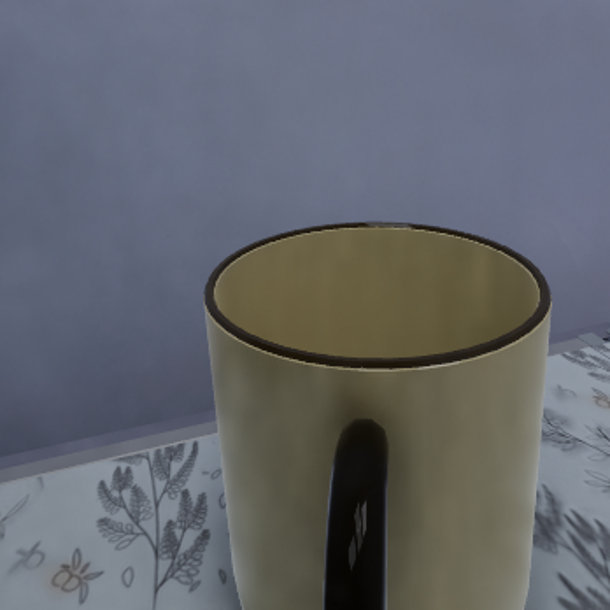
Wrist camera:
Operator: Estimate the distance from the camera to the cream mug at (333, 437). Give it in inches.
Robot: Approx. 4.9 in
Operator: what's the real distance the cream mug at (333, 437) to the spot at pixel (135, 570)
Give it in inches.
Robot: Approx. 4.1 in
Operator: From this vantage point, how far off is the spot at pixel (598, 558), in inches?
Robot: Approx. 7.7 in
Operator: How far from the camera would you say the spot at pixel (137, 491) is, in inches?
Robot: Approx. 9.0 in
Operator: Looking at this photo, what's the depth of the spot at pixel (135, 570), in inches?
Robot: Approx. 7.9 in
